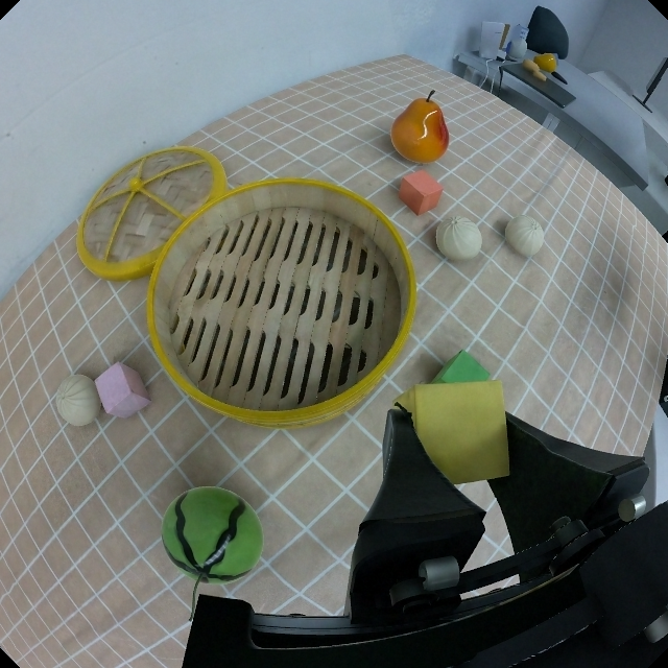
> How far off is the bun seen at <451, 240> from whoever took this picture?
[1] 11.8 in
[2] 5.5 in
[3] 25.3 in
[1] 11.8 in
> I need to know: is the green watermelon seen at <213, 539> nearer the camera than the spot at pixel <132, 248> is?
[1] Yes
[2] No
[1] Yes
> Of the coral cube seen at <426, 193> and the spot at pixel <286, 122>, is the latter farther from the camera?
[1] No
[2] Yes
[2] Yes
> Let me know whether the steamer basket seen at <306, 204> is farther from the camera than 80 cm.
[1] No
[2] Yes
[1] No
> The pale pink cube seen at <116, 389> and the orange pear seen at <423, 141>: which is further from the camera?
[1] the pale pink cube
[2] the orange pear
[2] the orange pear
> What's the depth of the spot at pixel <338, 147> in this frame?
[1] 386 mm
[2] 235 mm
[1] 386 mm
